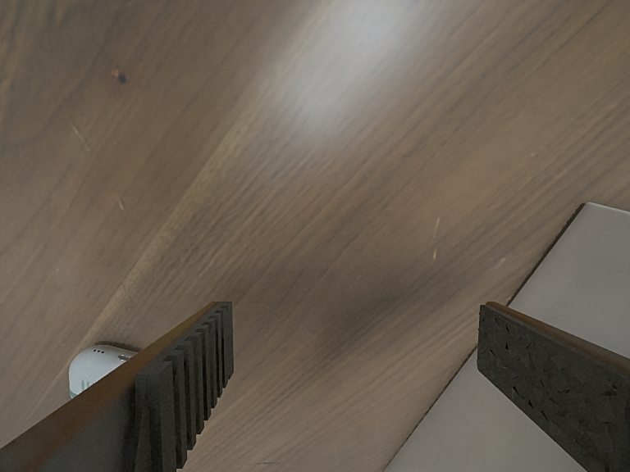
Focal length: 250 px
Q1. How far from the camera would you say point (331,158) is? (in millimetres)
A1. 114 mm

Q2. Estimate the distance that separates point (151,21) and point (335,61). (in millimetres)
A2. 74 mm

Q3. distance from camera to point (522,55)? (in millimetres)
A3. 97 mm

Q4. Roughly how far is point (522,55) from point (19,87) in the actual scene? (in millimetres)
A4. 211 mm

